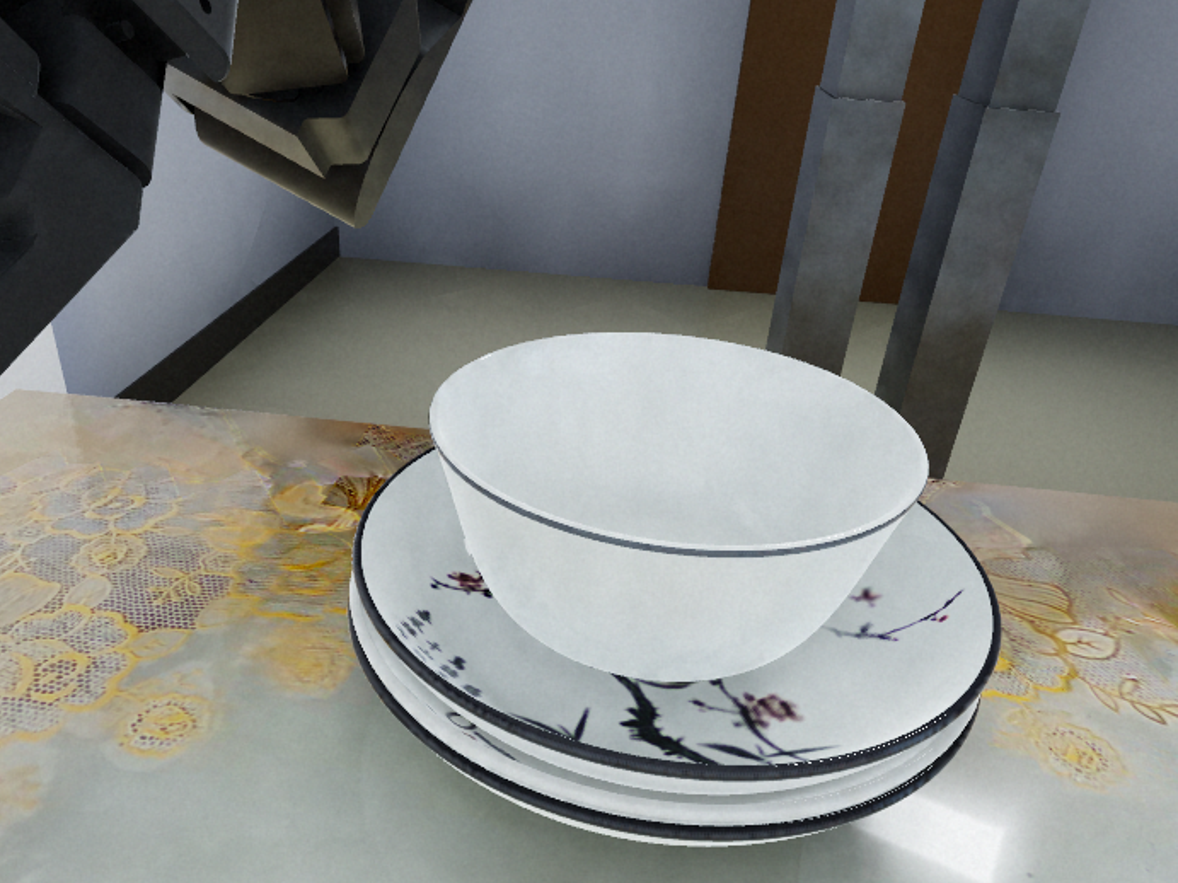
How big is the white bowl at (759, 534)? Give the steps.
Real span ≈ 10.7 cm
Edges: (455, 507), (911, 507)
Span in pixels = 911 − 455 = 456 px
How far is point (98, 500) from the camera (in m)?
0.375
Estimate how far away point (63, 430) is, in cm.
42.7
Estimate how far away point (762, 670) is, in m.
0.261
